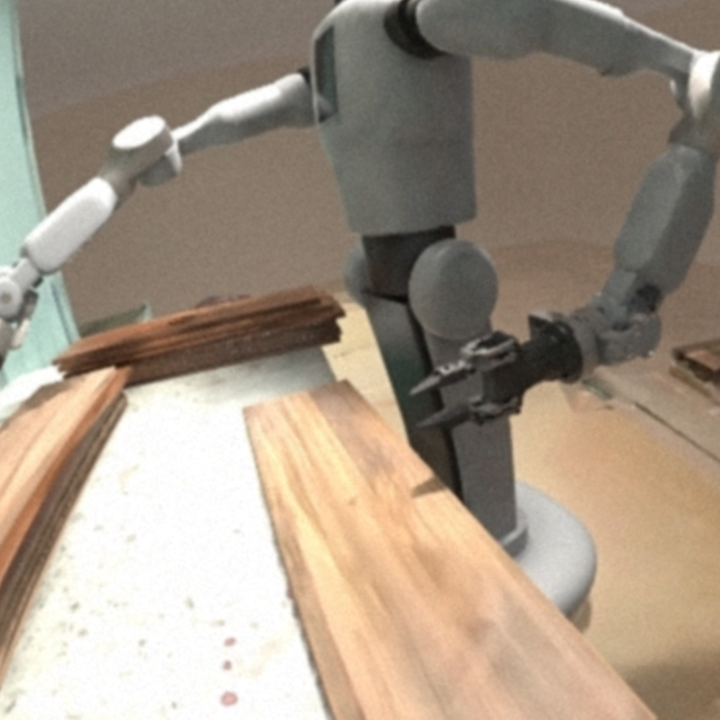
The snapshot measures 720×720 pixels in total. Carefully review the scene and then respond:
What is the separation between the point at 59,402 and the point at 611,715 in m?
0.83

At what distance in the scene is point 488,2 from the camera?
358mm

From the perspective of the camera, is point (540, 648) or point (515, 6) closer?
point (540, 648)

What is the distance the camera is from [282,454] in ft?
1.82

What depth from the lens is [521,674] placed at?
0.24 metres

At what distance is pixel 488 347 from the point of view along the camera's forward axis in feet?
1.49

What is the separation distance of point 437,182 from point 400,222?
81 mm

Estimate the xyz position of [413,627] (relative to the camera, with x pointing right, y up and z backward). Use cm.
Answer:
(4.4, -20.0, -29.5)

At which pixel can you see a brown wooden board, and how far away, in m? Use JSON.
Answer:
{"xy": [380, 570], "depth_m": 0.356}

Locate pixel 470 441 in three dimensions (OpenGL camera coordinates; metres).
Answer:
(0.188, -0.136, -0.737)

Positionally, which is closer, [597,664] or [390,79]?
[597,664]

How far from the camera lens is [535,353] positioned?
1.486 ft

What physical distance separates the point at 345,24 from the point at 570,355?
0.52 metres

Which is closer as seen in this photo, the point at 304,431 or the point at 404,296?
the point at 304,431

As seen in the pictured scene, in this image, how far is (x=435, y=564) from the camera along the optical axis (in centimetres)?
35.3

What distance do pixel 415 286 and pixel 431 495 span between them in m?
0.29

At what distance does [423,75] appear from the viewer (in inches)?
19.86

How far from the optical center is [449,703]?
22.9 cm
